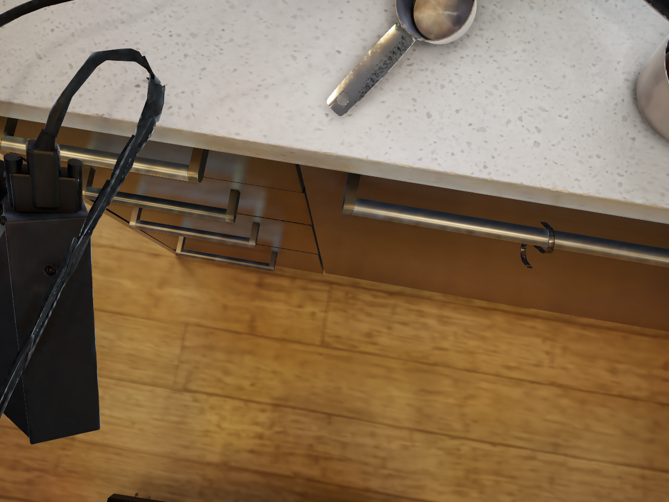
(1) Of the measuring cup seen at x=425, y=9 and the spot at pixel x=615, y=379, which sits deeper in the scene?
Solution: the spot at pixel x=615, y=379
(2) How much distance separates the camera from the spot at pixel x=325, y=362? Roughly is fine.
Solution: 1.3 m
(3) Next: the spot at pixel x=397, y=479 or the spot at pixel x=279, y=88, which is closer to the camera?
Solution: the spot at pixel x=279, y=88
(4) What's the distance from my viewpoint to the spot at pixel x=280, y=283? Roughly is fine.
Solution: 1.3 m
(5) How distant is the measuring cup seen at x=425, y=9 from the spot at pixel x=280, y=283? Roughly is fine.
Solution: 0.9 m
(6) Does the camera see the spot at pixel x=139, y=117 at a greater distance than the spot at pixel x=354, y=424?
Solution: no
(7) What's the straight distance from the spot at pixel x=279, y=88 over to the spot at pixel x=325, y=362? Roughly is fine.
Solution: 0.9 m
